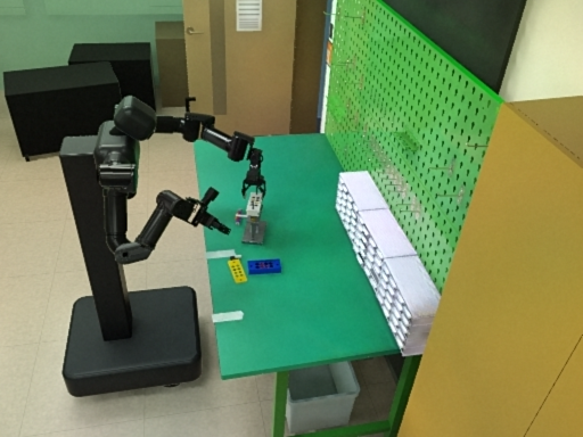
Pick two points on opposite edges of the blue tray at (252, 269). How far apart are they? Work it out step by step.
True size ≈ 14.9 cm
Edges: (248, 267), (281, 265)
Apparent size = sqrt((281 - 248)^2 + (267 - 265)^2) = 33 px
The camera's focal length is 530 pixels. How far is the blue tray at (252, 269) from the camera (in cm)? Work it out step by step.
Depth = focal length * true size / apparent size = 530 * 14.9 / 33 = 239.3 cm
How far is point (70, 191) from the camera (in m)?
2.194
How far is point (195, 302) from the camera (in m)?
3.022
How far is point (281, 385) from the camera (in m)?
2.141
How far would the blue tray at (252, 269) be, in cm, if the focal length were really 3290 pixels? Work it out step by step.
Depth = focal length * true size / apparent size = 3290 * 14.9 / 33 = 1485.5 cm
